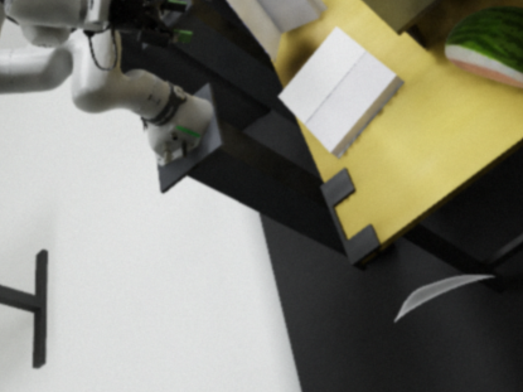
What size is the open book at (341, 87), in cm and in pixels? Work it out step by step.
Actual size ≈ 26.2 cm
Edges: (308, 128), (370, 54)
Size in pixels = √((370 − 308)² + (128 − 54)²) = 97 px
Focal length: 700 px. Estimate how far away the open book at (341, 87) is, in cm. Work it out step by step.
Depth = focal length × actual size ÷ size in pixels = 700 × 26.2 ÷ 97 = 189.1 cm
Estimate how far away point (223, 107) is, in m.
3.211
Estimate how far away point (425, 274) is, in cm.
236.8
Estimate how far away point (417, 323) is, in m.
2.308
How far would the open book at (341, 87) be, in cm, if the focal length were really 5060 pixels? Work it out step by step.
Depth = focal length × actual size ÷ size in pixels = 5060 × 26.2 ÷ 97 = 1366.7 cm
